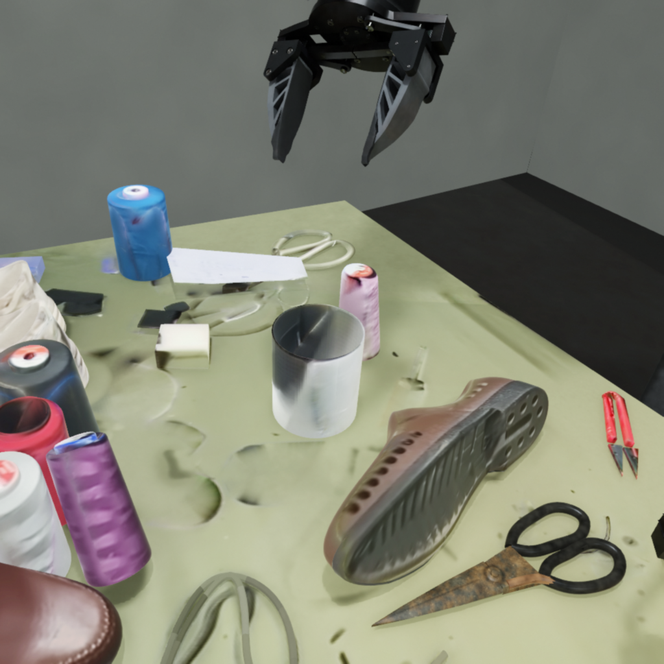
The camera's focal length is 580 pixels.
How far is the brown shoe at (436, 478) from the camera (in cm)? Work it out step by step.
Real span ≈ 8.8 cm
Edges: (387, 434), (466, 505)
Span in pixels = √((466 − 387)² + (505 − 434)²) = 106 px
Depth = focal length × real span ÷ span in pixels = 580 × 8.8 ÷ 106 = 48.2 cm
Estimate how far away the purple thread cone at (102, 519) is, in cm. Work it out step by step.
Real span ≈ 10.6 cm
Edges: (75, 435), (123, 580)
Span in pixels = √((123 − 75)² + (580 − 435)²) = 153 px
Depth = focal length × real span ÷ span in pixels = 580 × 10.6 ÷ 153 = 40.2 cm
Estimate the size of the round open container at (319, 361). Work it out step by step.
Real span ≈ 12.8 cm
Edges: (318, 304), (318, 438)
Span in pixels = 438 − 304 = 134 px
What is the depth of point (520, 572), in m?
0.443
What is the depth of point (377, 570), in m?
0.417
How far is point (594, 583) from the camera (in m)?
0.438
